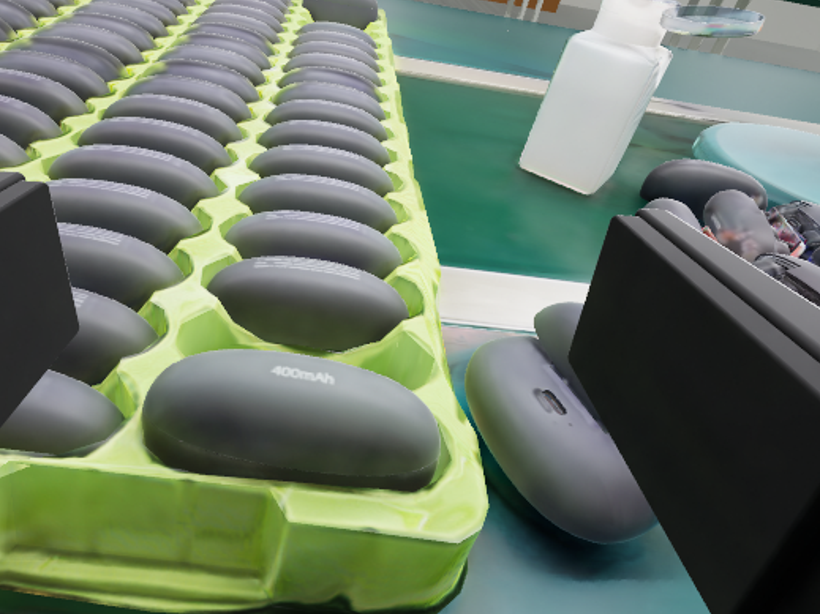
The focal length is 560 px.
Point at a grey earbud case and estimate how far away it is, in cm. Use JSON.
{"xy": [300, 411], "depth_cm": 11.5}
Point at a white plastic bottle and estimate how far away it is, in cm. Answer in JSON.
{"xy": [626, 27], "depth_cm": 30.2}
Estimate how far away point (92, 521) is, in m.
0.121
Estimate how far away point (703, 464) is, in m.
0.050
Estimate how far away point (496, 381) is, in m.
0.165
